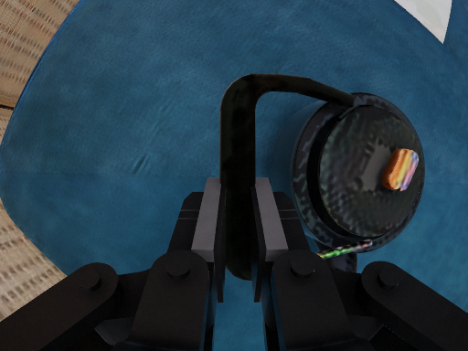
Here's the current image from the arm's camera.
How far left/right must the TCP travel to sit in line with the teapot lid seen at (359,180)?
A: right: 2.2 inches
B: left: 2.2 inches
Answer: A
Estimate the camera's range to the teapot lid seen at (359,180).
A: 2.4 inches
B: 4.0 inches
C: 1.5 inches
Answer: B
